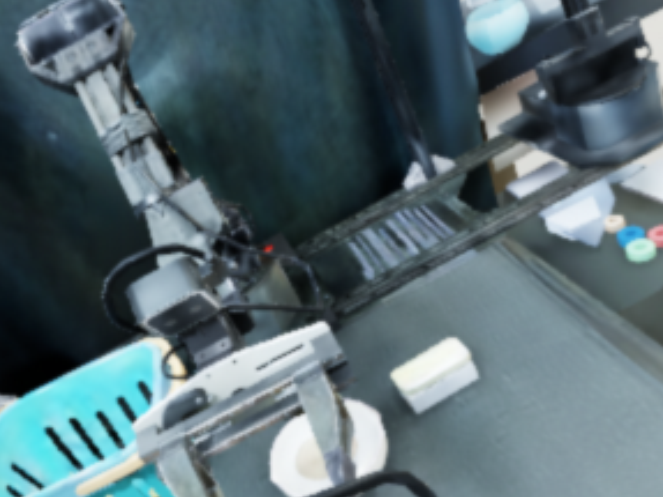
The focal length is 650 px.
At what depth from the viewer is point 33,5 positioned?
76.8 centimetres

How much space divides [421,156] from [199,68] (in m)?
0.340

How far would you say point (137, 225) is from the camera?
3.065ft

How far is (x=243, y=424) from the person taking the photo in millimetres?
429

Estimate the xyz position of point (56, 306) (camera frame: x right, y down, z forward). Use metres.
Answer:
(-0.413, 0.087, 0.918)

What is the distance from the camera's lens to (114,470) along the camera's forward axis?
572 millimetres

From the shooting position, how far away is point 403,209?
3.240 ft

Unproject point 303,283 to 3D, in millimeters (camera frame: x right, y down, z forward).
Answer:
(-41, 47, 865)

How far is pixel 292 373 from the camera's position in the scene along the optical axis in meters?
0.416

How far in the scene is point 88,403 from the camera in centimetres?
73.8

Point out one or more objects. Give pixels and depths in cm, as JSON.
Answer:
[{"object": "white rectangular board", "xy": [661, 174], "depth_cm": 116.6}]

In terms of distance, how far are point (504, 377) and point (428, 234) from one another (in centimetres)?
29.0

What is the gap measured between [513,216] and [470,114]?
0.823 ft

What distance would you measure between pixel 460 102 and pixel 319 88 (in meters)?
0.239

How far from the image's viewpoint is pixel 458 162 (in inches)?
38.99
